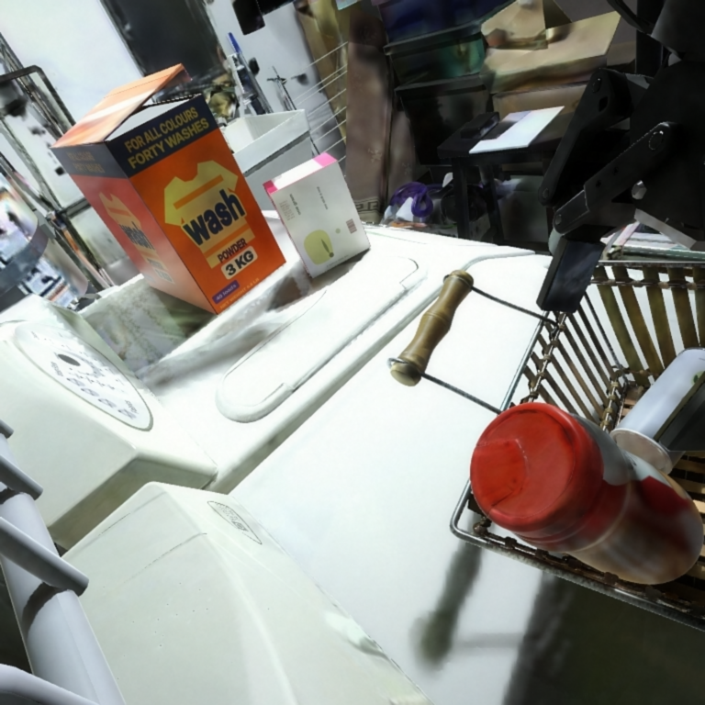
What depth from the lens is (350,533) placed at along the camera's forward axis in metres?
0.377

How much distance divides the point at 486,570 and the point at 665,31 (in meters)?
0.306

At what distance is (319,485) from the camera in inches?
16.68

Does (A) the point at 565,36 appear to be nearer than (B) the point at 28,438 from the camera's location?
No

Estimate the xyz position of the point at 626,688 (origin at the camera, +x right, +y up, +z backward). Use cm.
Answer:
(14.8, -18.2, -25.2)

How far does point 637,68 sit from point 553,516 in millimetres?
925

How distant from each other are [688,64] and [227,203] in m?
0.626

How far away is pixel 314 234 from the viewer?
2.236ft

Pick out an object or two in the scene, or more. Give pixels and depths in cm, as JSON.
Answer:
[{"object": "slatted basket", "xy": [408, 376], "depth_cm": 28.8}, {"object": "red-lidded container", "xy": [666, 533], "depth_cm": 23.2}, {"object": "detergent box", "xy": [173, 172], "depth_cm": 62.7}]

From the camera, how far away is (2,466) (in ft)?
0.235

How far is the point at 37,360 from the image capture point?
496 millimetres

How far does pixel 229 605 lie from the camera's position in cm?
28.2

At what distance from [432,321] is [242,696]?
0.235 meters

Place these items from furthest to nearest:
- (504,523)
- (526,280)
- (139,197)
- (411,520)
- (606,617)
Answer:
(139,197), (526,280), (411,520), (606,617), (504,523)

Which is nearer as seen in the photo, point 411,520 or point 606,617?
point 606,617

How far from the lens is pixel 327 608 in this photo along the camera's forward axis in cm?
32.2

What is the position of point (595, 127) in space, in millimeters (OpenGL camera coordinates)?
(102, 94, -195)

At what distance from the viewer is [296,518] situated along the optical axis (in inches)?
15.96
